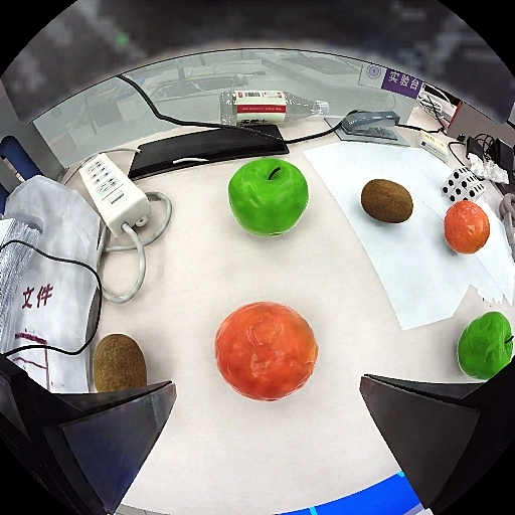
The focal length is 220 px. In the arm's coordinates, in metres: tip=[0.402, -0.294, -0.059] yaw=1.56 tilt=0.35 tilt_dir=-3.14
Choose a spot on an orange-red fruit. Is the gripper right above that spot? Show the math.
Orange-red fruit: at (258, 345)
Going straight down, the gripper lands at: (261, 383)
Gap right in the image ≈ -0.002 m
Gap up in the image ≈ 0.023 m
Image right, in the arm's axes = (cos(yaw), sin(yaw)) = (cos(1.56), sin(1.56)) = (0.011, 1.000)
Image up, in the arm's axes = (-sin(yaw), cos(yaw)) = (-1.000, 0.011)
Move = gap right · image right + gap up · image up = -0.002 · (0.011, 1.000) + 0.023 · (-1.000, 0.011) = (-0.023, -0.002) m
Goal = tip + move = (0.402, -0.294) + (-0.023, -0.002) = (0.379, -0.296) m
Length of the move = √((-0.023)² + (-0.002)²) = 0.023 m
Lined up (within 0.02 m)? 0.023 ≥ 0.02, so no
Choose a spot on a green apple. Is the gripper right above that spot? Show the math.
Green apple: at (474, 347)
Going straight down, the gripper lands at: (261, 383)
Gap right in the image ≈ 0.221 m
Gap up in the image ≈ -0.011 m (as if seen from straight overhead; perspective puts the point's pixel above the landing spot)
Image right, in the arm's axes = (cos(yaw), sin(yaw)) = (cos(1.56), sin(1.56)) = (0.011, 1.000)
Image up, in the arm's axes = (-sin(yaw), cos(yaw)) = (-1.000, 0.011)
Move = gap right · image right + gap up · image up = 0.221 · (0.011, 1.000) + (-0.011) · (-1.000, 0.011) = (0.013, 0.221) m
Goal = tip + move = (0.402, -0.294) + (0.013, 0.221) = (0.415, -0.073) m
Length of the move = √(0.013² + 0.221²) = 0.221 m
Lined up (within 0.02 m)? 0.221 ≥ 0.02, so no
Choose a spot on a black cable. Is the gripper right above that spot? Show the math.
Black cable: at (207, 125)
Going straight down, the gripper lands at: (261, 383)
Gap right in the image ≈ -0.070 m
Gap up in the image ≈ 0.283 m
Image right, in the arm's axes = (cos(yaw), sin(yaw)) = (cos(1.56), sin(1.56)) = (0.011, 1.000)
Image up, in the arm's axes = (-sin(yaw), cos(yaw)) = (-1.000, 0.011)
Move = gap right · image right + gap up · image up = -0.070 · (0.011, 1.000) + 0.283 · (-1.000, 0.011) = (-0.284, -0.067) m
Goal = tip + move = (0.402, -0.294) + (-0.284, -0.067) = (0.118, -0.361) m
Length of the move = √((-0.284)² + (-0.067)²) = 0.292 m
Lined up (within 0.02 m)? 0.292 ≥ 0.02, so no
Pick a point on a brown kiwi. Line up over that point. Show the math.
Brown kiwi: at (397, 201)
Going straight down, the gripper lands at: (261, 383)
Gap right in the image ≈ 0.156 m
Gap up in the image ≈ 0.164 m
Image right, in the arm's axes = (cos(yaw), sin(yaw)) = (cos(1.56), sin(1.56)) = (0.011, 1.000)
Image up, in the arm's axes = (-sin(yaw), cos(yaw)) = (-1.000, 0.011)
Move = gap right · image right + gap up · image up = 0.156 · (0.011, 1.000) + 0.164 · (-1.000, 0.011) = (-0.162, 0.158) m
Goal = tip + move = (0.402, -0.294) + (-0.162, 0.158) = (0.240, -0.136) m
Length of the move = √((-0.162)² + 0.158²) = 0.226 m
Already lined up (within 0.02 m)? 0.226 ≥ 0.02, so no
